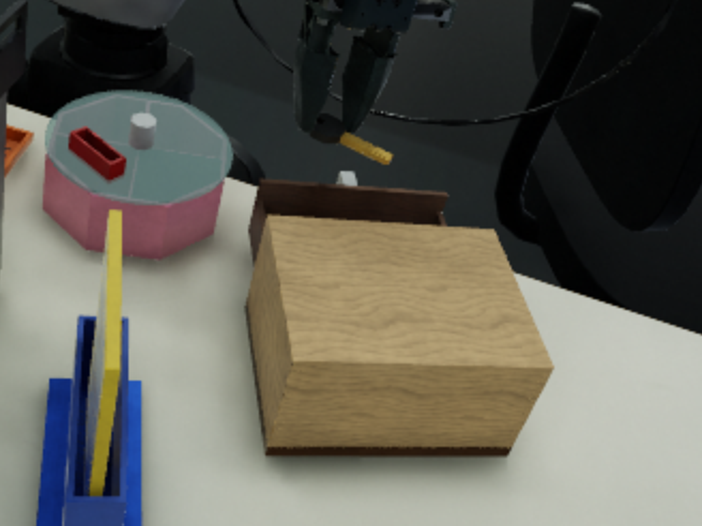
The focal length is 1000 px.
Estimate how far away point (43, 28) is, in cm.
225.0
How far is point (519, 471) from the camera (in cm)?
57.2
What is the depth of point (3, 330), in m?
0.57
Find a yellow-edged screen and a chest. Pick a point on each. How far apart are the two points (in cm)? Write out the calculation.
Yellow-edged screen: at (108, 332), depth ≈ 40.3 cm
Chest: at (433, 370), depth ≈ 51.7 cm
Gap across the image ≈ 14.9 cm
Depth gap = 51.7 - 40.3 = 11.4 cm
Distance = √(gap across the image² + depth gap²) = √(14.9² + 11.4²) = 18.8 cm
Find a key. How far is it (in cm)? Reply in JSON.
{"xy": [332, 129], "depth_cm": 57.3}
